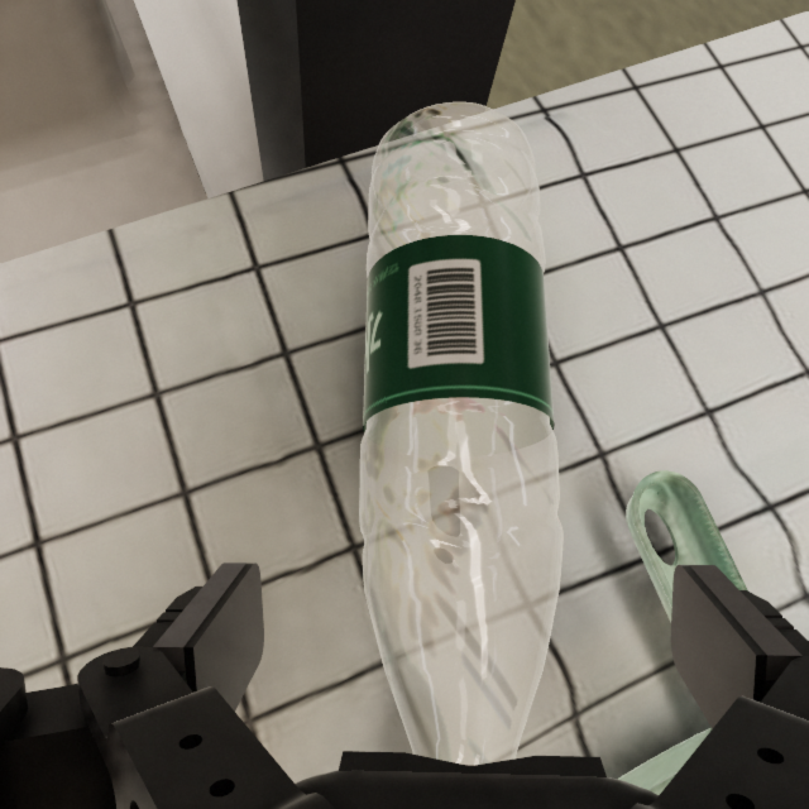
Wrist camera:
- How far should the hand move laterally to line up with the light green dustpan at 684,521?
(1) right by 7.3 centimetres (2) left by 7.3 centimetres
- (1)
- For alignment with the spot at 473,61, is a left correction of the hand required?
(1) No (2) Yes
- (1)
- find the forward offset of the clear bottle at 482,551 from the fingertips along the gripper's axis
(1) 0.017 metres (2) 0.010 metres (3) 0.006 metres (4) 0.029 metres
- (4)
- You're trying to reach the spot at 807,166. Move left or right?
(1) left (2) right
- (2)
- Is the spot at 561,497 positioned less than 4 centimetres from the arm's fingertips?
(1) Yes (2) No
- (2)
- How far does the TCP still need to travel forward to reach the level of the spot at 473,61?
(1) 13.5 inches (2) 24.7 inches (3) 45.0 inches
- (1)
